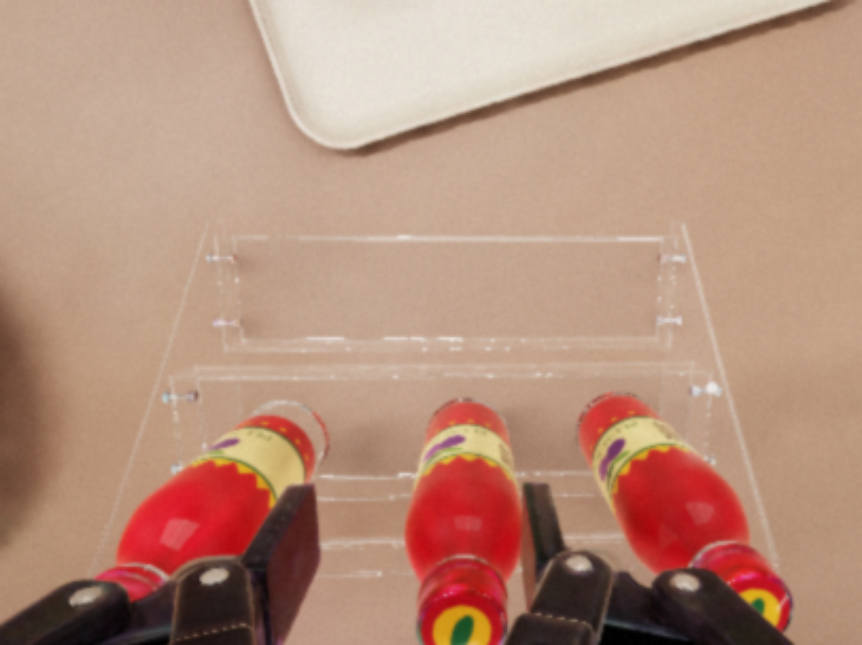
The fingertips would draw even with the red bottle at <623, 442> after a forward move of 122 millimeters.
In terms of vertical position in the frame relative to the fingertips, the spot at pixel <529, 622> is further down.
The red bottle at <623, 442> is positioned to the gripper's right.
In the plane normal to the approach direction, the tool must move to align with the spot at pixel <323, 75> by 75 millimeters to the left and 162 millimeters up.
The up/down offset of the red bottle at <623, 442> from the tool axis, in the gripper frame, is 28 millimeters down.
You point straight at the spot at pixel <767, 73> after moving 212 millimeters to the right and 167 millimeters up.
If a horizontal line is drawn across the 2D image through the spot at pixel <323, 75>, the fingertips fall below it.
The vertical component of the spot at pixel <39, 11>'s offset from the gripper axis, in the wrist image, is 197 millimeters up.
